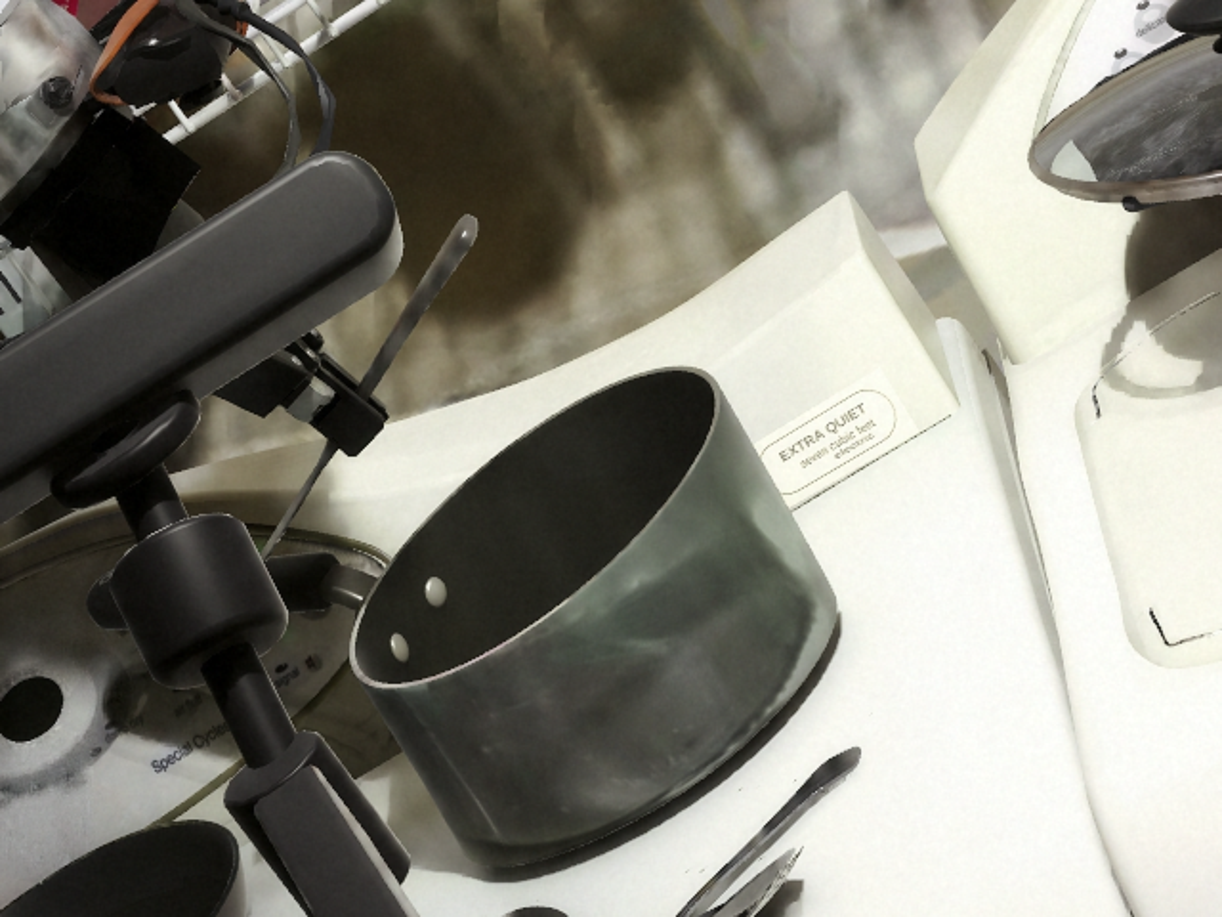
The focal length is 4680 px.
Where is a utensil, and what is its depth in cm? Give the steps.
Pixel: (459, 239)
Edge pixels: (357, 395), (475, 218)
Size in pixels = √((475 - 357)² + (395 - 218)²) = 213 px
True size ≈ 9.0 cm
Depth = focal length × true size / size in pixels = 4680 × 9.0 / 213 = 197.7 cm
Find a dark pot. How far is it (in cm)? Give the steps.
Pixel: (581, 644)
Edge pixels: (385, 722), (792, 515)
Size in pixels = √((792 - 385)² + (722 - 515)²) = 457 px
True size ≈ 18.3 cm
Depth = focal length × true size / size in pixels = 4680 × 18.3 / 457 = 187.4 cm
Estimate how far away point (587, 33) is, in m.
2.353
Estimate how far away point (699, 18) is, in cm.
235.2
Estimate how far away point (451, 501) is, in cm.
198.0
